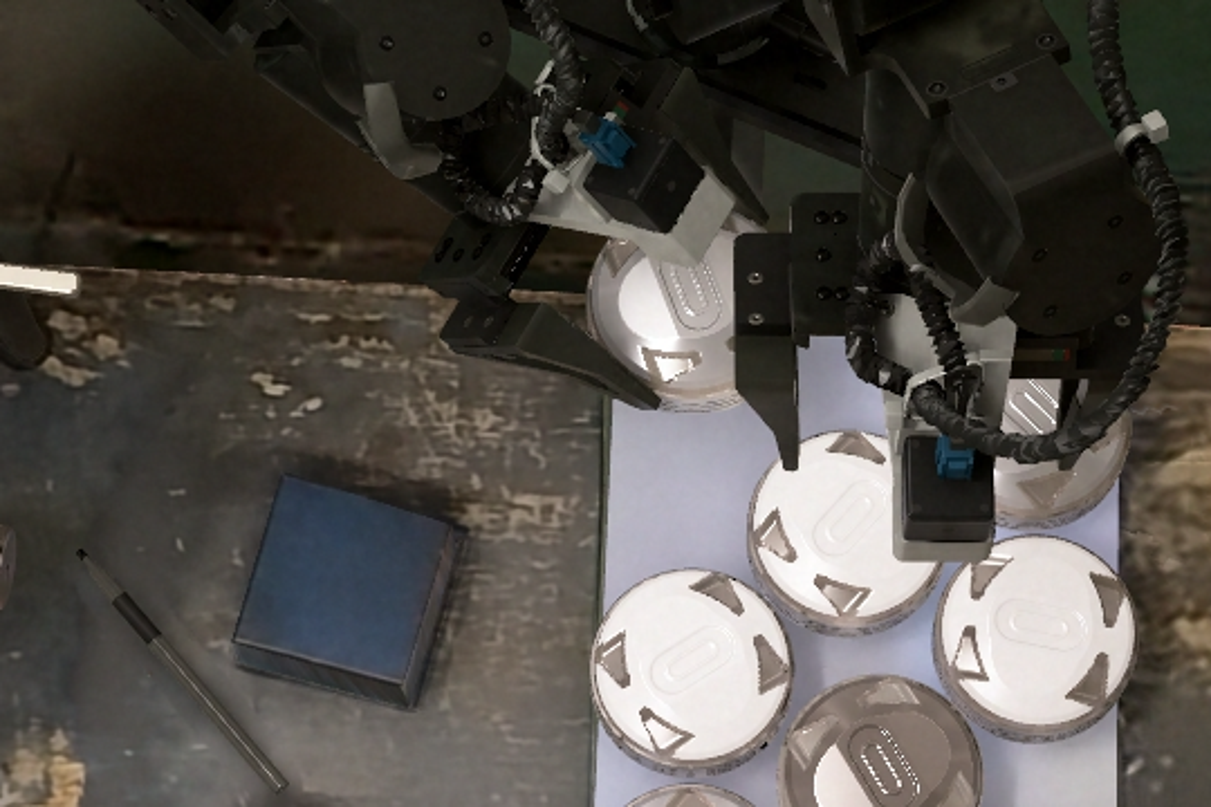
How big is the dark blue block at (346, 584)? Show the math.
Real size ~ 7.8 cm
Opposite edges: (317, 683), (372, 500)
Apparent size = sqrt((372 - 317)**2 + (683 - 500)**2) = 191 px
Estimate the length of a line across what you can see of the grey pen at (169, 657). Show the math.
Real size ~ 13.3 cm
Opposite edges: (78, 550), (283, 791)
Apparent size = sqrt((283 - 78)**2 + (791 - 550)**2) = 316 px
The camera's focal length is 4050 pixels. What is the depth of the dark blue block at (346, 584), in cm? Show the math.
Depth = focal length * real size / apparent size = 4050 * 7.8 / 191 = 165.4 cm
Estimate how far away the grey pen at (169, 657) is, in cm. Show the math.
Depth = focal length * real size / apparent size = 4050 * 13.3 / 316 = 170.5 cm
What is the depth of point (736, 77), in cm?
171.1
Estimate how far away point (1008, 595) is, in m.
1.623
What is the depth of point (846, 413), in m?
1.691
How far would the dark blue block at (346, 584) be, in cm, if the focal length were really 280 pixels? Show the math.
Depth = focal length * real size / apparent size = 280 * 7.8 / 191 = 11.4 cm
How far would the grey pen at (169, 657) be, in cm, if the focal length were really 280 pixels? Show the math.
Depth = focal length * real size / apparent size = 280 * 13.3 / 316 = 11.8 cm
